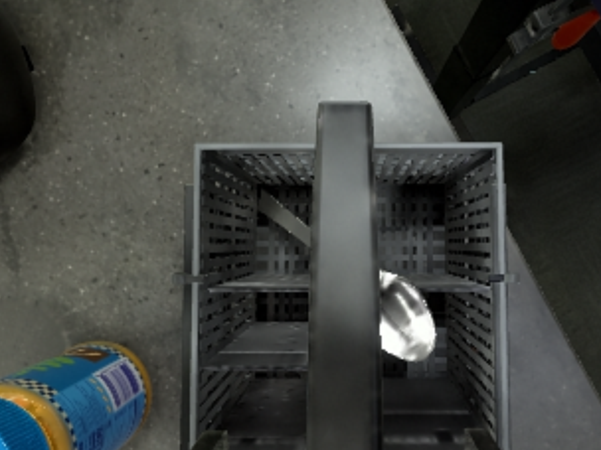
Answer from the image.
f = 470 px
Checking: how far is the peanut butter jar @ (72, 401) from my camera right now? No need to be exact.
0.27 meters.
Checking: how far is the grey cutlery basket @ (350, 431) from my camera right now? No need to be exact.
0.12 meters.
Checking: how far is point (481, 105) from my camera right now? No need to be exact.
1.25 meters.
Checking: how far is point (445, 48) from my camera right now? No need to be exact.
1.26 meters.
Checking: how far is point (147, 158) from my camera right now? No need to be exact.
0.36 meters.
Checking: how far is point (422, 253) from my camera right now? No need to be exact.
0.33 meters.
